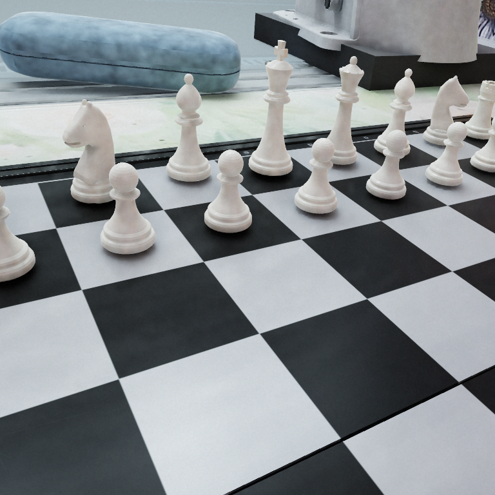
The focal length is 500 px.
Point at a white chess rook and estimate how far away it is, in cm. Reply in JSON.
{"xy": [479, 126], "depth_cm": 27.7}
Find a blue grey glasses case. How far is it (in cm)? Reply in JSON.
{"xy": [56, 54], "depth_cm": 32.9}
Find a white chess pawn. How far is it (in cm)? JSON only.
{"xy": [230, 217], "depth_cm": 16.5}
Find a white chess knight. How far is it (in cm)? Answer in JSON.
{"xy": [447, 99], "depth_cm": 25.6}
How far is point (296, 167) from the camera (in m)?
0.222
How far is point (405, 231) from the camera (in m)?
0.182
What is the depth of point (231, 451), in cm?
9.9
